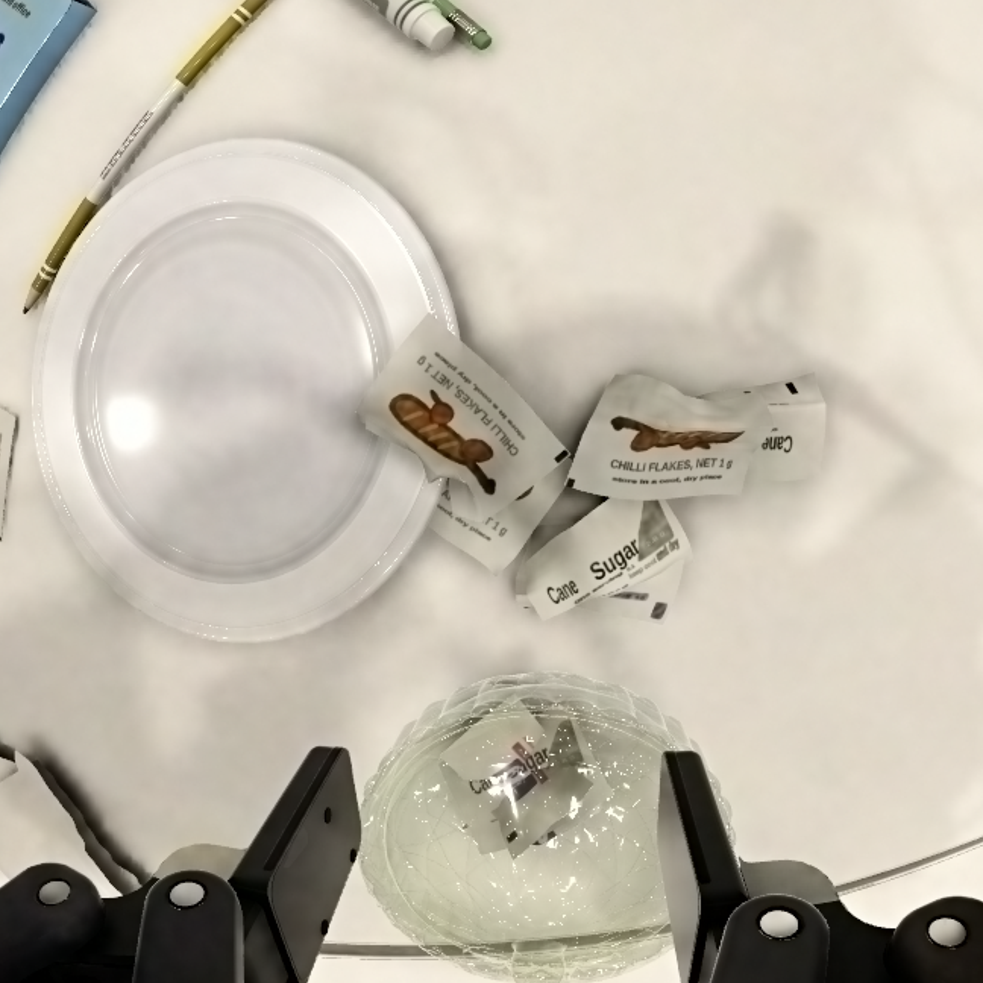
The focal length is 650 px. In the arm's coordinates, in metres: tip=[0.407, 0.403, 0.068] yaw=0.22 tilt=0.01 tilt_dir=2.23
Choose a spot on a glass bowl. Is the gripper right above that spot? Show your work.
Glass bowl: pixel (499, 686)
Spot straight below the gripper: (534, 602)
Offset right in the image ≈ -0.009 m
Offset up in the image ≈ -0.018 m
Image right, in the arm's axes = (cos(yaw), sin(yaw)) = (cos(0.22), sin(0.22)) = (0.976, 0.218)
Image up, in the arm's axes = (-sin(yaw), cos(yaw)) = (-0.218, 0.976)
Move = offset right × image right + offset up × image up = -0.009 × (0.976, 0.218) + (-0.018) × (-0.218, 0.976) = (-0.005, -0.020) m
Goal = tip + move = (0.407, 0.403) + (-0.005, -0.020) = (0.402, 0.383) m
Distance to move = √((-0.005)² + (-0.020)²) = 0.021 m
Lined up (within 0.02 m)? 0.021 ≥ 0.02, so no
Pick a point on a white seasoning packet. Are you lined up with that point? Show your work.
White seasoning packet: pixel (458, 414)
Spot straight below the gripper: (534, 602)
Offset right in the image ≈ -0.024 m
Offset up in the image ≈ 0.061 m
Image right, in the arm's axes = (cos(yaw), sin(yaw)) = (cos(0.22), sin(0.22)) = (0.976, 0.218)
Image up, in the arm's axes = (-sin(yaw), cos(yaw)) = (-0.218, 0.976)
Move = offset right × image right + offset up × image up = -0.024 × (0.976, 0.218) + 0.061 × (-0.218, 0.976) = (-0.037, 0.054) m
Goal = tip + move = (0.407, 0.403) + (-0.037, 0.054) = (0.370, 0.457) m
Distance to move = √((-0.037)² + 0.054²) = 0.065 m
Lined up (within 0.02 m)? 0.065 ≥ 0.02, so no
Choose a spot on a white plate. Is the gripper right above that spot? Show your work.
White plate: pixel (216, 360)
Spot straight below the gripper: (534, 602)
Offset right in the image ≈ -0.119 m
Offset up in the image ≈ 0.084 m
Image right, in the arm's axes = (cos(yaw), sin(yaw)) = (cos(0.22), sin(0.22)) = (0.976, 0.218)
Image up, in the arm's axes = (-sin(yaw), cos(yaw)) = (-0.218, 0.976)
Move = offset right × image right + offset up × image up = -0.119 × (0.976, 0.218) + 0.084 × (-0.218, 0.976) = (-0.134, 0.056) m
Goal = tip + move = (0.407, 0.403) + (-0.134, 0.056) = (0.273, 0.459) m
Distance to move = √((-0.134)² + 0.056²) = 0.145 m
Lined up (within 0.02 m)? 0.145 ≥ 0.02, so no
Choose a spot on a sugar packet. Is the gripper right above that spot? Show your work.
Sugar packet: pixel (800, 442)
Spot straight below the gripper: (534, 602)
Offset right in the image ≈ 0.091 m
Offset up in the image ≈ 0.052 m
Image right, in the arm's axes = (cos(yaw), sin(yaw)) = (cos(0.22), sin(0.22)) = (0.976, 0.218)
Image up, in the arm's axes = (-sin(yaw), cos(yaw)) = (-0.218, 0.976)
Move = offset right × image right + offset up × image up = 0.091 × (0.976, 0.218) + 0.052 × (-0.218, 0.976) = (0.077, 0.071) m
Goal = tip + move = (0.407, 0.403) + (0.077, 0.071) = (0.484, 0.474) m
Distance to move = √(0.077² + 0.071²) = 0.105 m
Lined up (within 0.02 m)? 0.105 ≥ 0.02, so no
